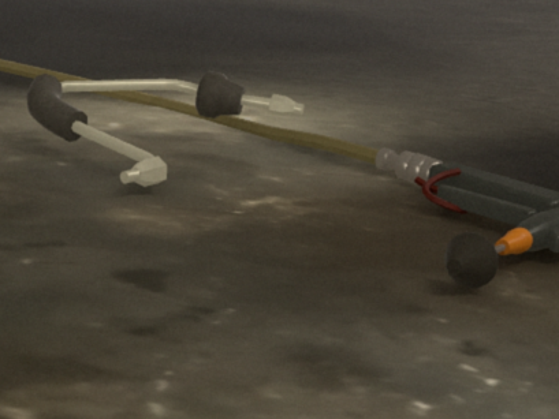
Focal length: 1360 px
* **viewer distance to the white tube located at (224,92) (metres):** 1.00
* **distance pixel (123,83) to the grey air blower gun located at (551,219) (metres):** 0.35
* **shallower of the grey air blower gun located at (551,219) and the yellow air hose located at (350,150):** grey air blower gun
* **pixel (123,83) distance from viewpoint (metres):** 1.00
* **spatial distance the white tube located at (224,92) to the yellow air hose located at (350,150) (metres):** 0.10
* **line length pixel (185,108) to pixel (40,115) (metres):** 0.19
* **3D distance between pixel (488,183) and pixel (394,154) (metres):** 0.09
